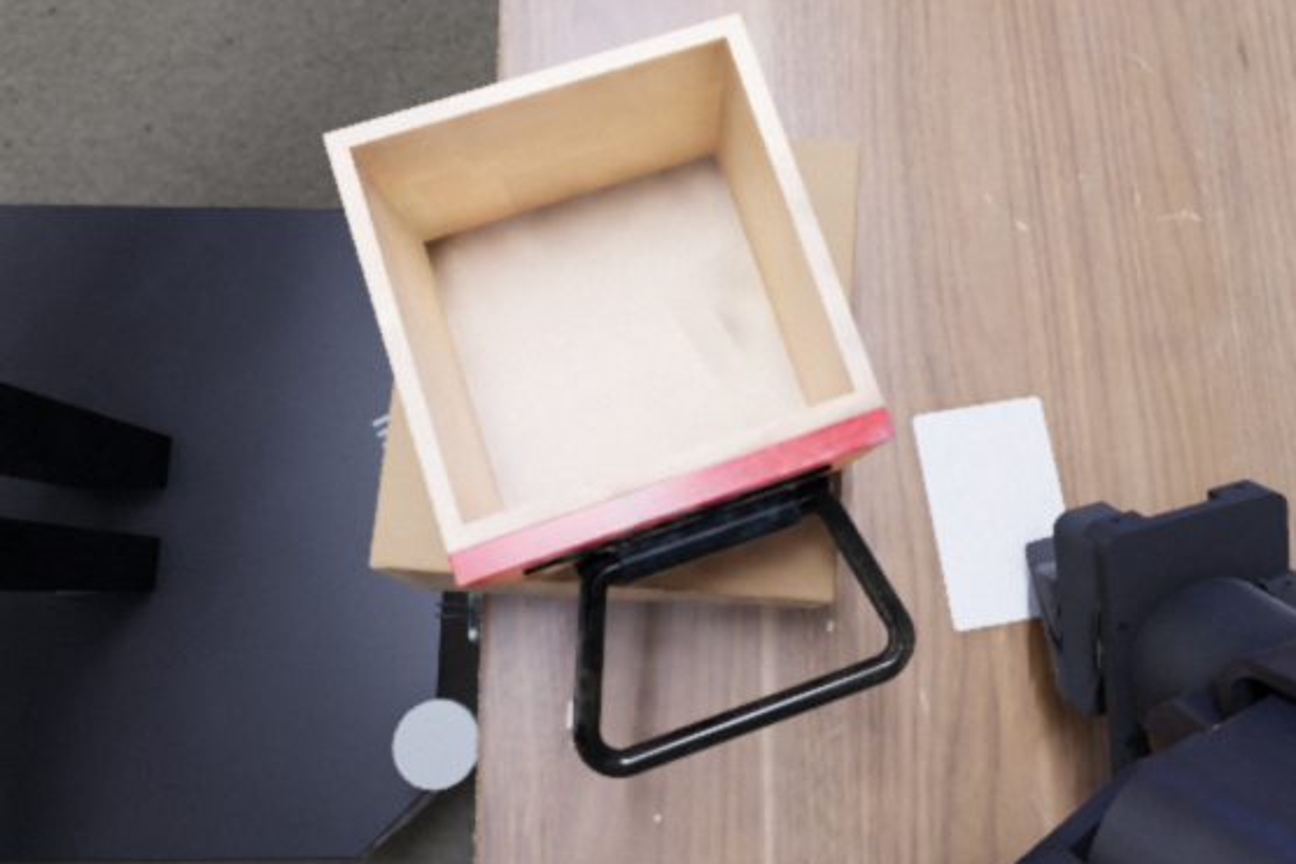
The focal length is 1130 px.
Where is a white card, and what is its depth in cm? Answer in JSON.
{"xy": [1001, 471], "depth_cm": 45.9}
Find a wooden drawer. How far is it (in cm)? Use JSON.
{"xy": [677, 301], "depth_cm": 37.4}
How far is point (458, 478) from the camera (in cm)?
28.8
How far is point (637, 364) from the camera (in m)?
0.369
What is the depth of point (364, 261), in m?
0.283
